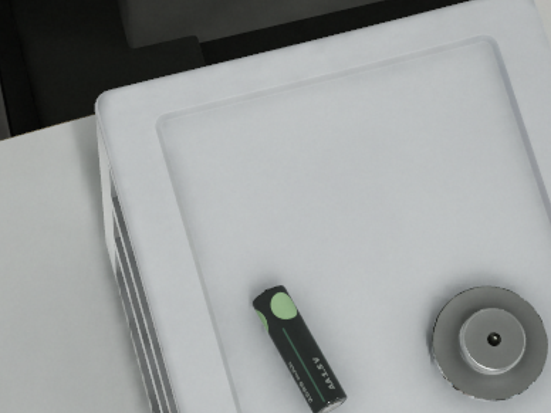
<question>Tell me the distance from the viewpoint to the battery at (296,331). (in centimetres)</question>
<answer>Its depth is about 77.5 cm.</answer>
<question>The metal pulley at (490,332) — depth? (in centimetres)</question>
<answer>It's about 77.6 cm away.</answer>
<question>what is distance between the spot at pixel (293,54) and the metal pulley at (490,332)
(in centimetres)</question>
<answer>Looks like 13.7 cm.</answer>
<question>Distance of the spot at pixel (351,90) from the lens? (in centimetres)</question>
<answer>Roughly 82.3 cm.</answer>
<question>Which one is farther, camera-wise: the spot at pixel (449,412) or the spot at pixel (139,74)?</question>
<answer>The spot at pixel (139,74) is deeper.</answer>
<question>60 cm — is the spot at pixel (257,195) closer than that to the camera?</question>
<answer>No.</answer>
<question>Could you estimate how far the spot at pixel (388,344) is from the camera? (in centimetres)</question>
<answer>Around 79.1 cm.</answer>
